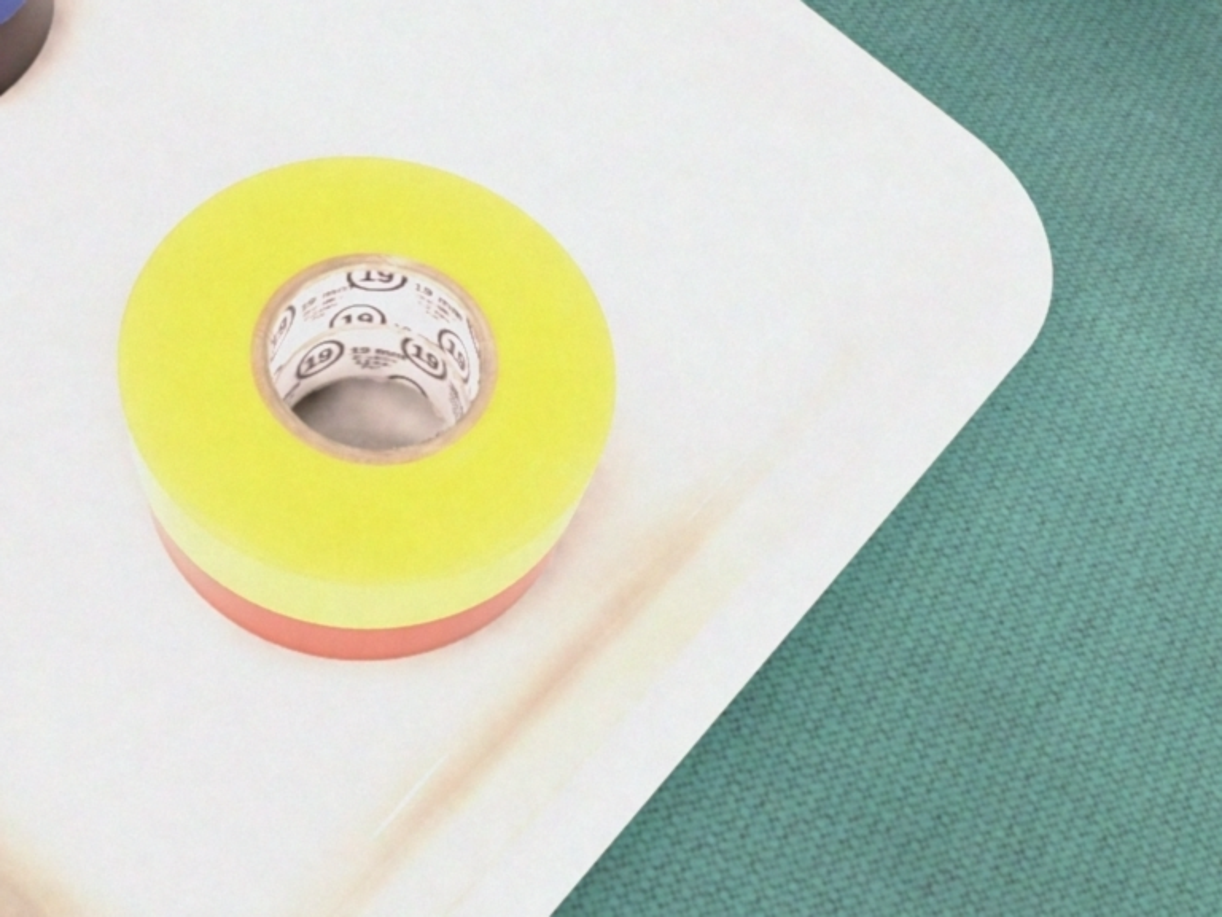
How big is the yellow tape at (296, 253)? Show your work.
Actual size ≈ 7.3 cm
Opposite edges: (119, 391), (615, 391)
Apparent size = 615 - 119 = 496 px
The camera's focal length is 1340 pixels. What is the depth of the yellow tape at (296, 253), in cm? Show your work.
Distance = focal length · actual size / apparent size = 1340 · 7.3 / 496 = 19.7 cm
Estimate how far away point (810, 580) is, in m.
0.198
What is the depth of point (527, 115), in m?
0.280
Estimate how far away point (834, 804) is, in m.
0.230
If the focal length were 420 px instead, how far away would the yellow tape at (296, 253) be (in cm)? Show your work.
Distance = focal length · actual size / apparent size = 420 · 7.3 / 496 = 6.2 cm
